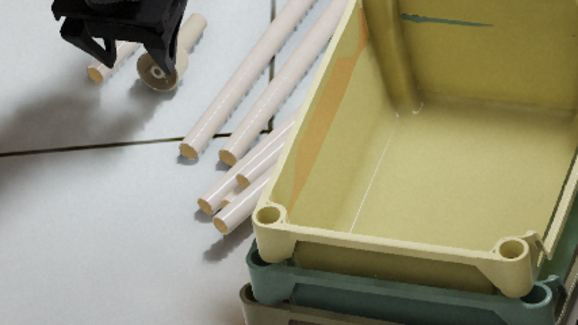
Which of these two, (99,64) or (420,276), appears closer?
(420,276)

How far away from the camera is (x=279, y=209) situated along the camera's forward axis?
9.482ft

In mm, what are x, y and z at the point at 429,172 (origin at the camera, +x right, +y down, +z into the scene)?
(115, 8, 3067)

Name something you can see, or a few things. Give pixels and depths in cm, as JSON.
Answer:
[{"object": "yellow plastic bin", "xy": [502, 164], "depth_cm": 306.2}, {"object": "beige tube", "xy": [326, 16], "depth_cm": 331.2}]

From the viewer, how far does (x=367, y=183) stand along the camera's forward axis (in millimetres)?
3065

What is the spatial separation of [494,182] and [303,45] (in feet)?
1.014

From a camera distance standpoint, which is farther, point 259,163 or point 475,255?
point 259,163

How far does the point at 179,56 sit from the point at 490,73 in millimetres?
322

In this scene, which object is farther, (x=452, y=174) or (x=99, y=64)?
(x=99, y=64)

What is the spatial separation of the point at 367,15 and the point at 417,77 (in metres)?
0.081

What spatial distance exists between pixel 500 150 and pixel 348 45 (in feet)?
0.508

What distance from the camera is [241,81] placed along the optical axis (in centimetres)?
327.0

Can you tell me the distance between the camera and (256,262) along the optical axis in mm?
2926

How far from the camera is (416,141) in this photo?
3.095m

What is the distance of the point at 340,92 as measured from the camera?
3034 mm

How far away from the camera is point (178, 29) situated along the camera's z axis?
323.7cm

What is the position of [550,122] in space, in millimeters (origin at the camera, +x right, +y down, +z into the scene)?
(215, -33, 3089)

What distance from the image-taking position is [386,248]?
285.1 cm
